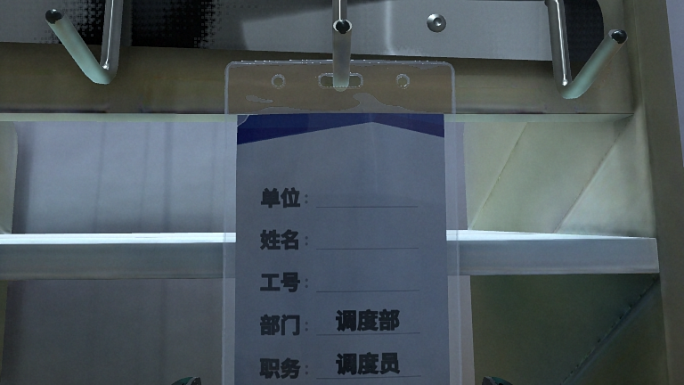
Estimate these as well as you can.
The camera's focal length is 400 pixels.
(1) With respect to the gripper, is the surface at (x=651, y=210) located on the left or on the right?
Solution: right
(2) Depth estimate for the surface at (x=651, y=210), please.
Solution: 14.2 centimetres
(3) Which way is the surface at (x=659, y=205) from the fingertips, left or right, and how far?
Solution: right: 11.2 centimetres
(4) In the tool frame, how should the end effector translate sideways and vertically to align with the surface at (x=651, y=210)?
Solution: right: 11.0 centimetres, then up: 3.4 centimetres
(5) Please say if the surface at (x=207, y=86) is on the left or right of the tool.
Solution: left
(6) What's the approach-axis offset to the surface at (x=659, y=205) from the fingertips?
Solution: 3.0 centimetres
